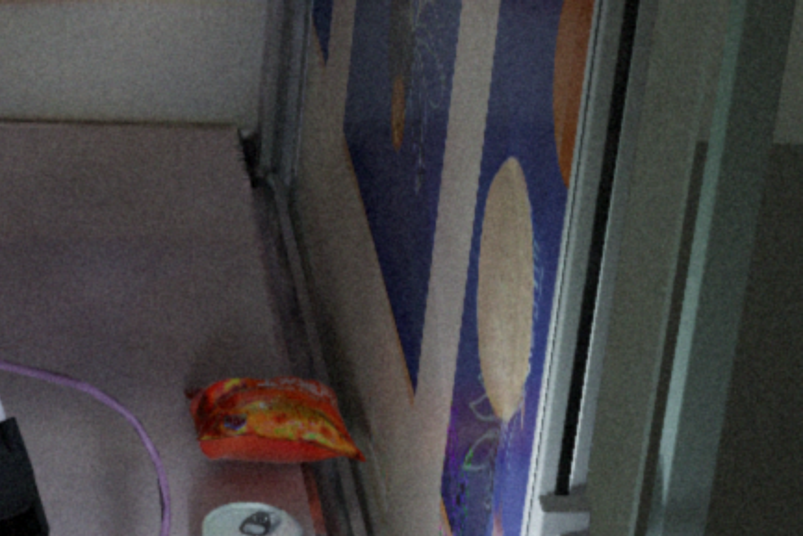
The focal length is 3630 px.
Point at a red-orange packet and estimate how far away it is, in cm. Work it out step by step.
Position in the image: (230, 431)
Edge pixels: (193, 420), (342, 420)
Size in the image = 342 - 193 = 149 px
Actual size ≈ 11.5 cm
Depth = focal length × actual size / size in the image = 3630 × 11.5 / 149 = 280.2 cm
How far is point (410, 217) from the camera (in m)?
2.681
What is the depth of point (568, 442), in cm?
220.3
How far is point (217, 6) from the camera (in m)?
3.216
